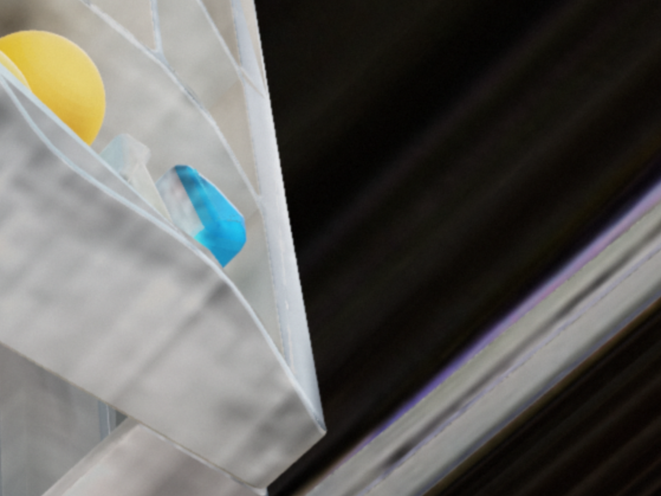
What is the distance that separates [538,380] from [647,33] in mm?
185

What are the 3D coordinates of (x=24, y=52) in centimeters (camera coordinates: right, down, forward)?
(-7.1, -4.5, 71.6)

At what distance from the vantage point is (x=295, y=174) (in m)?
1.447

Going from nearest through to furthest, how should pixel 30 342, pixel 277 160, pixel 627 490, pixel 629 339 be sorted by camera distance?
pixel 30 342 < pixel 277 160 < pixel 627 490 < pixel 629 339

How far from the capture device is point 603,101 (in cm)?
144.1

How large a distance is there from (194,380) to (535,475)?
745mm

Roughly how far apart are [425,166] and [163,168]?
0.691m

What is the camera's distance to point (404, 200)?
1.462m

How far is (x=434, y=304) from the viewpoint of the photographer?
149.8 cm

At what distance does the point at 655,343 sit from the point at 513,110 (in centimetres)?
12.7

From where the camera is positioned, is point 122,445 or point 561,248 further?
point 561,248

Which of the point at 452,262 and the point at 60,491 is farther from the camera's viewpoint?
the point at 452,262

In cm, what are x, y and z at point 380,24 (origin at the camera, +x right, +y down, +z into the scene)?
(2.3, -10.2, 140.4)

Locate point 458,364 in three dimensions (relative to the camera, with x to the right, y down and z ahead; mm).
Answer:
(63, 57, 1520)

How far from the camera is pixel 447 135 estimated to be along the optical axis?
144.1 cm

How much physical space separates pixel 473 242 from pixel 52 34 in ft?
2.516

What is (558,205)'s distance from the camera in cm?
147.2

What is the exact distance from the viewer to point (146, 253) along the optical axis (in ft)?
2.197

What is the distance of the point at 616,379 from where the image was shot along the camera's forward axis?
4.667ft

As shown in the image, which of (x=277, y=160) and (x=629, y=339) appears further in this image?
(x=629, y=339)

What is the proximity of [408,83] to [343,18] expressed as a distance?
0.049 meters

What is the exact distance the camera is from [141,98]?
75.2cm

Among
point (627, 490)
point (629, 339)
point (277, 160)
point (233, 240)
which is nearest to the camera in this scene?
point (233, 240)
